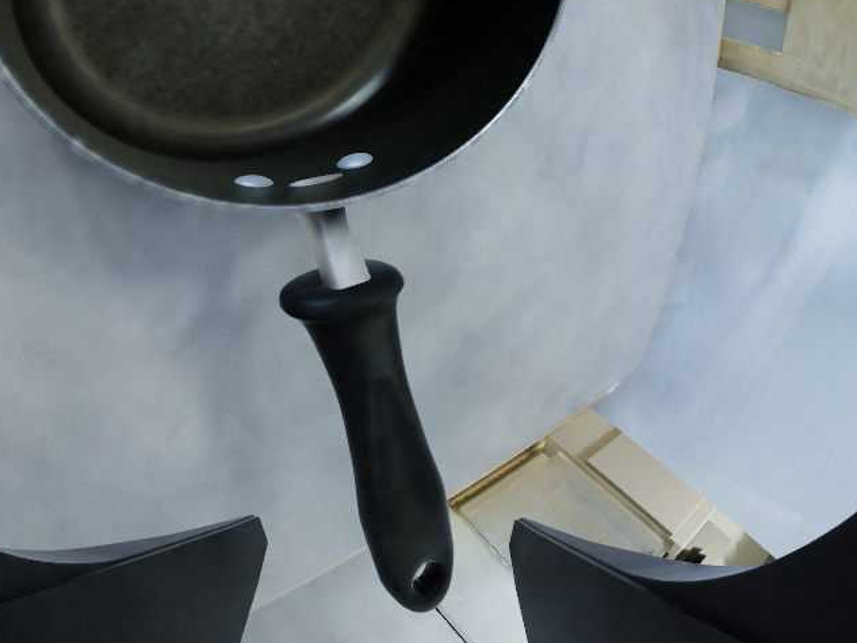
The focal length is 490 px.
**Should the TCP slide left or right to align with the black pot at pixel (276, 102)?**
left

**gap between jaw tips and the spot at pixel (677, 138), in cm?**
40.3

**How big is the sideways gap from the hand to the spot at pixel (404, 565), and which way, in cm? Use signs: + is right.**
+0.4

